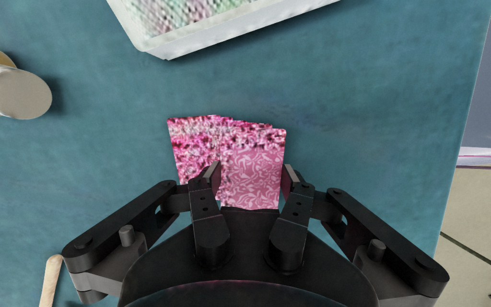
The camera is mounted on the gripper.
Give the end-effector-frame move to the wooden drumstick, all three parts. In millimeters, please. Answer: 273 millimetres left / 158 millimetres down / 18 millimetres forward
